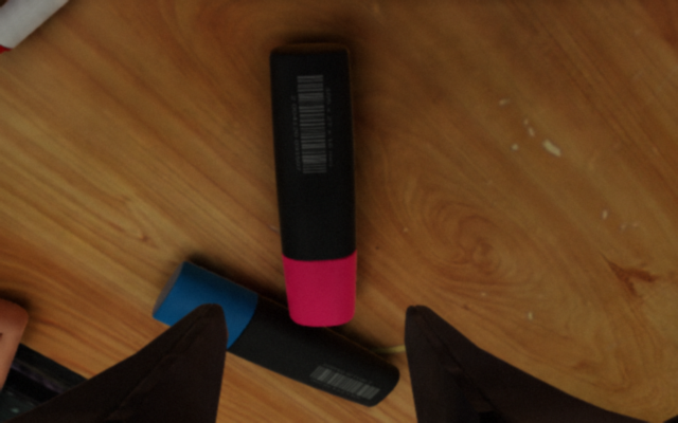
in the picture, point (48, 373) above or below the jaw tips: Below
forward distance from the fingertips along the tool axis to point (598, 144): 0.069 m
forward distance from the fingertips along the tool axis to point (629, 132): 0.070 m
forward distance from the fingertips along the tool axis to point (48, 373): 0.052 m
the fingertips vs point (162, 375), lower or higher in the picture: Higher
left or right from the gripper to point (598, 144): Right
